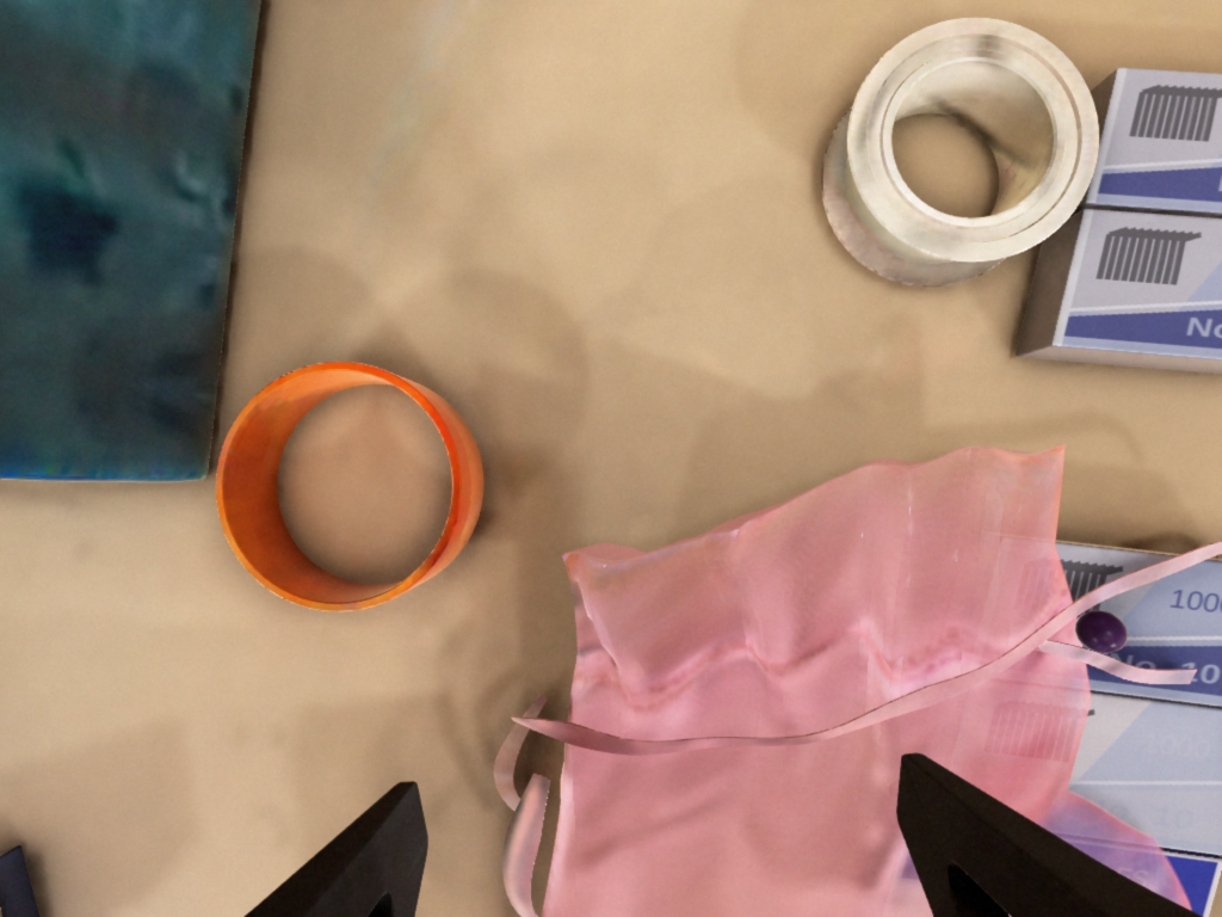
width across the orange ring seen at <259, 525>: 58 mm
